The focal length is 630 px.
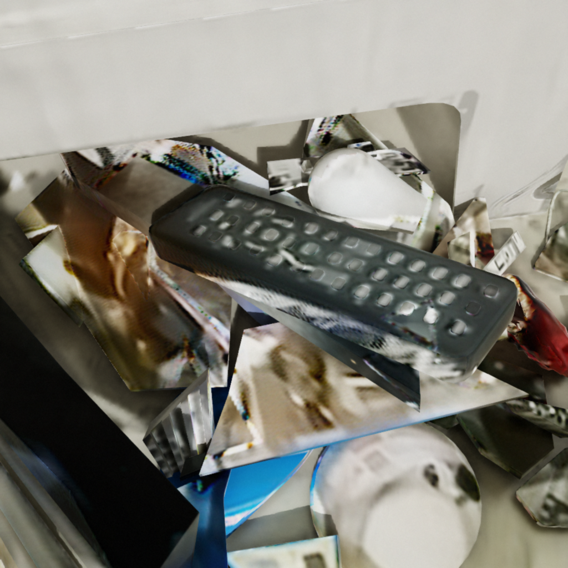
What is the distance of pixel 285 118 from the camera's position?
0.934 ft

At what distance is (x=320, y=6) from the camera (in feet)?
0.78

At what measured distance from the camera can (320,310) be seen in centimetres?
26.7

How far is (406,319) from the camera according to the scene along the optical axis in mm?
253

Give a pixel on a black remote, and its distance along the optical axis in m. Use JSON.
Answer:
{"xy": [208, 239], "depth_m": 0.300}

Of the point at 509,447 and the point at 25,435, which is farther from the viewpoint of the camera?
the point at 509,447

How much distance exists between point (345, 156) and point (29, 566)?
0.724 ft

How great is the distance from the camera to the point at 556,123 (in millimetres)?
306

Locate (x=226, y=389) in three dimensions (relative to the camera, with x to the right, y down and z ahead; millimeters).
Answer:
(-29, 54, 324)

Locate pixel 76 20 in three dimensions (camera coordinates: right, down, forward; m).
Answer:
(-0.076, -0.097, 0.233)

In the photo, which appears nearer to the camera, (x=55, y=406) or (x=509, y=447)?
(x=55, y=406)

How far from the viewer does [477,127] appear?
0.30 meters

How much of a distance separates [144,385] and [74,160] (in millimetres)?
160

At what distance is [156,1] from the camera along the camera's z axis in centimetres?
23.2

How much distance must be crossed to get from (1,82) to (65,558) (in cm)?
18.2

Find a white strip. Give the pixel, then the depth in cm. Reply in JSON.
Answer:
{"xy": [502, 263], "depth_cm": 31.8}

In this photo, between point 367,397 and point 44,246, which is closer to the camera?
point 367,397

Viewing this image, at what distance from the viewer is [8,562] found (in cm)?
17.1

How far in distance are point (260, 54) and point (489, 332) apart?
0.14 meters

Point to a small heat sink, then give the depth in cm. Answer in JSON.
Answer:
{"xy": [189, 434], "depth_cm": 28.2}

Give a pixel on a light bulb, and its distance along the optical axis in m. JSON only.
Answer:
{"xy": [367, 188], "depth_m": 0.306}
